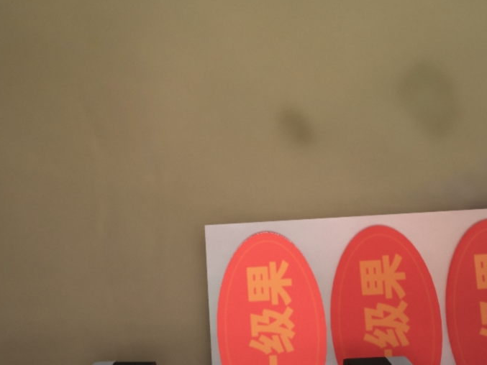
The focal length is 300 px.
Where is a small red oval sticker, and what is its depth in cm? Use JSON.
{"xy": [266, 319], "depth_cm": 9.3}
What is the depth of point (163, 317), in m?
0.097
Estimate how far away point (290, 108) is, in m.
0.100
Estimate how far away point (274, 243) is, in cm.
9.4
